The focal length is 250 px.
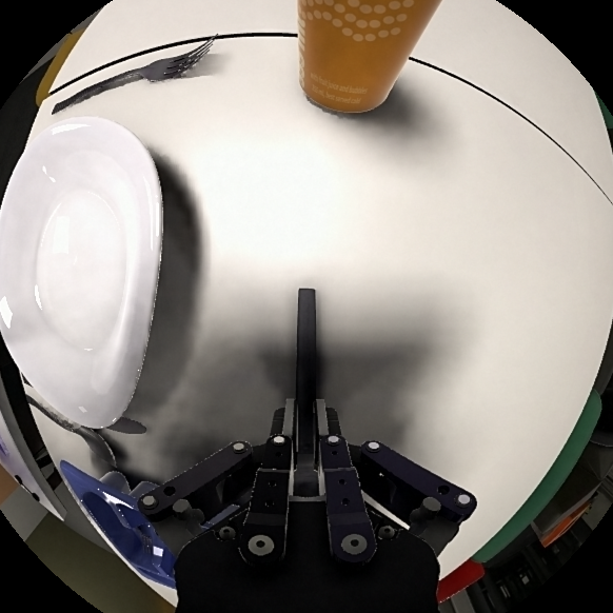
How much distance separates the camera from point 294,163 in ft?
0.416

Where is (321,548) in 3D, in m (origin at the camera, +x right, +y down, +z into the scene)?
(0.005, 0.071, 0.049)

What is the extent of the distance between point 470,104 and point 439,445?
0.270m

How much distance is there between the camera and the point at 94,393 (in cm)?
12.1

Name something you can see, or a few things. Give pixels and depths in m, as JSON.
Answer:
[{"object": "white plate", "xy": [71, 309], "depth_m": 0.135}, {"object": "spoon", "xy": [98, 447], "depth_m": 0.162}, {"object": "ribbed fork", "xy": [161, 66], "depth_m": 0.104}]

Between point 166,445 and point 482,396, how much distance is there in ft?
0.850

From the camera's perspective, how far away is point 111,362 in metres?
0.121

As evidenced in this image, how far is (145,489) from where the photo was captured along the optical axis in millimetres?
156

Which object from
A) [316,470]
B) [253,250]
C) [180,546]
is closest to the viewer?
[180,546]

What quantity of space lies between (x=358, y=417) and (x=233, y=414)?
0.280ft

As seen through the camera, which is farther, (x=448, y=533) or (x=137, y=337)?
(x=137, y=337)

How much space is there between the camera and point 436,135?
0.122m

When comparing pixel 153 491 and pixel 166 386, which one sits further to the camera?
pixel 166 386

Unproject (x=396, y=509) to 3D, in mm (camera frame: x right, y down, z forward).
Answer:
(38, 86, 77)

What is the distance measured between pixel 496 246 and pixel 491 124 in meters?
0.100

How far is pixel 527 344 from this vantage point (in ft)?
0.493

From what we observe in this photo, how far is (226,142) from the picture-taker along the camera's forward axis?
0.403 ft

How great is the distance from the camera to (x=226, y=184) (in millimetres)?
128
